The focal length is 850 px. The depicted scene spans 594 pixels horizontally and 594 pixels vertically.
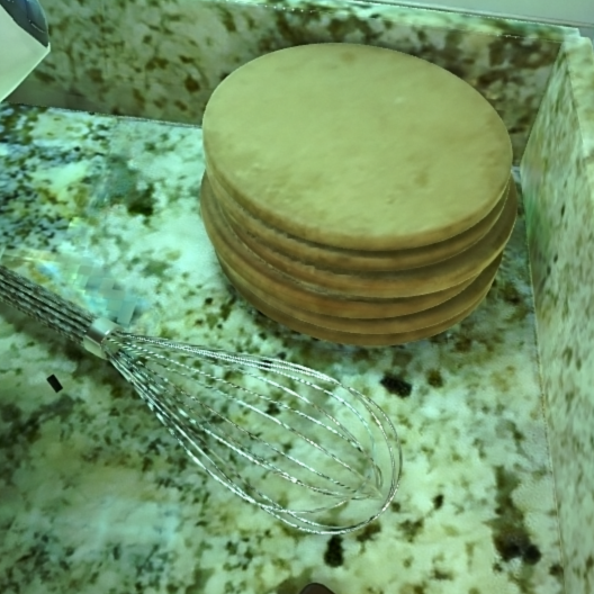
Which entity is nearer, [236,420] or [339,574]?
[339,574]

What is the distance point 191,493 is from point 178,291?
0.135m

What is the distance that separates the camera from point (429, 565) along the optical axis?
0.407m

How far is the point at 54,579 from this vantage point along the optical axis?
1.265 ft

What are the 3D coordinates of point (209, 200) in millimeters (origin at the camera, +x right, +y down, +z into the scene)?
(-50, -55, 491)

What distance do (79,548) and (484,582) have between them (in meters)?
0.192

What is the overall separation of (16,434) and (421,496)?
209 mm

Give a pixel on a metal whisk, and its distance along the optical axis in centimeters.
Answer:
[109,339], 43.9 centimeters

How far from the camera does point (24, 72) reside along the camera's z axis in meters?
0.322

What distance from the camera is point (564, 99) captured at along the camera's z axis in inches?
20.29

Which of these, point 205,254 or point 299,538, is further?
point 205,254

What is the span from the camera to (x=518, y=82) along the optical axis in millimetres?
561

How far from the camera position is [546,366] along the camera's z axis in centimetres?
48.1

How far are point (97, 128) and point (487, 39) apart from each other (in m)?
0.272

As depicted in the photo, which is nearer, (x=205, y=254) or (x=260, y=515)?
(x=260, y=515)

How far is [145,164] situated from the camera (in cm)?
58.2

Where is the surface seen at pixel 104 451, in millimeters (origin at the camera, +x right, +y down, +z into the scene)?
(-98, 79, 432)

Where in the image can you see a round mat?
(410, 143)

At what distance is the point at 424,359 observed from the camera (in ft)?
1.609
